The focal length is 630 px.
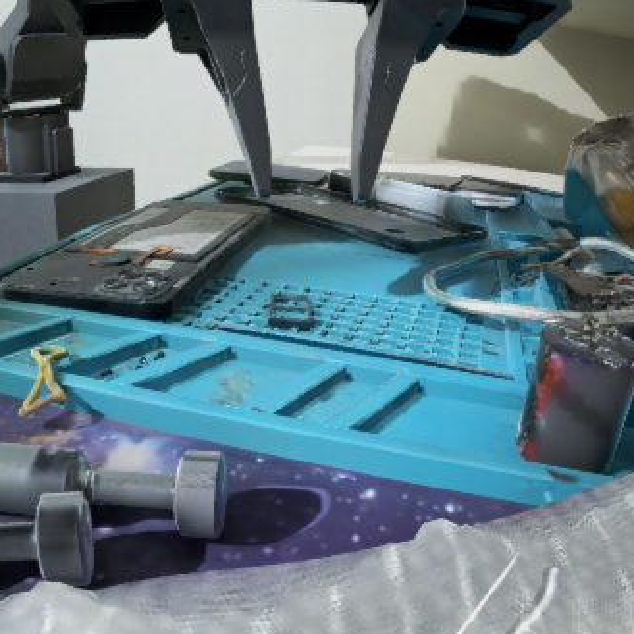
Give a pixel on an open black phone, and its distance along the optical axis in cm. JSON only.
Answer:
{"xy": [155, 243], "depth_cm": 27.5}

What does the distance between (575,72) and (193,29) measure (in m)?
0.651

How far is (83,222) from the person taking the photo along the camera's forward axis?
0.530 m

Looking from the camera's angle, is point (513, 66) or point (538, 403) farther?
point (513, 66)

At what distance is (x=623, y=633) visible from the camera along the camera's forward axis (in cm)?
9.4

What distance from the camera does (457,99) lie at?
2.488ft

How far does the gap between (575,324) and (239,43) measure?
0.443 feet

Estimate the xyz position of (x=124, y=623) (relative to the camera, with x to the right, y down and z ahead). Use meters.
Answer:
(-0.027, 0.044, 0.080)

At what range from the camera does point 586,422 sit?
13.8cm

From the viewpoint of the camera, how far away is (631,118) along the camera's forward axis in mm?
359

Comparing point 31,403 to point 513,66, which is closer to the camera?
point 31,403

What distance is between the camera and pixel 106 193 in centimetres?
56.2

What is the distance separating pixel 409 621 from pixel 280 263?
212 millimetres

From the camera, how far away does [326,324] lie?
223 mm

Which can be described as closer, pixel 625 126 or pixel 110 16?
pixel 110 16

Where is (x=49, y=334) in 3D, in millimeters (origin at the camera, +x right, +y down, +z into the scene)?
(-89, 5, 199)

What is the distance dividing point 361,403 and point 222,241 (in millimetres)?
144

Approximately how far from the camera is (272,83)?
1752mm
